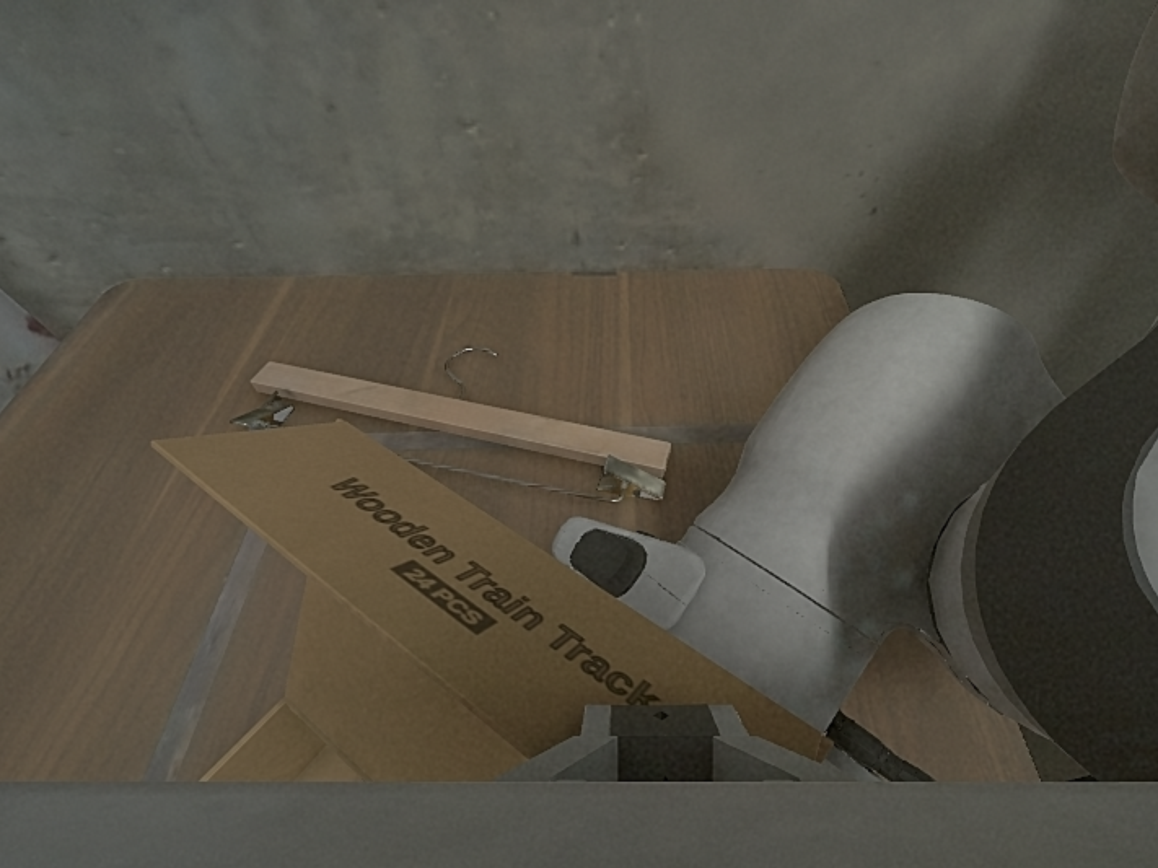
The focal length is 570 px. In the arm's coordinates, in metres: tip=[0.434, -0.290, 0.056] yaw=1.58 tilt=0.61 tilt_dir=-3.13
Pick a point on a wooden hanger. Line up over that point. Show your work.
Wooden hanger: at (585, 443)
Going straight down, the gripper lands at: (654, 752)
Offset right in the image: about -0.035 m
Offset up in the image: about 0.247 m
Image right, in the arm's axes = (cos(yaw), sin(yaw)) = (cos(1.58), sin(1.58)) = (-0.009, 1.000)
Image up, in the arm's axes = (-sin(yaw), cos(yaw)) = (-1.000, -0.009)
Move = offset right * image right + offset up * image up = -0.035 * (-0.009, 1.000) + 0.247 * (-1.000, -0.009) = (-0.247, -0.037) m
Goal = tip + move = (0.434, -0.290) + (-0.247, -0.037) = (0.187, -0.327) m
Distance to move = sqrt((-0.247)^2 + (-0.037)^2) = 0.250 m
Already lined up (within 0.02 m)? 0.250 >= 0.02, so no
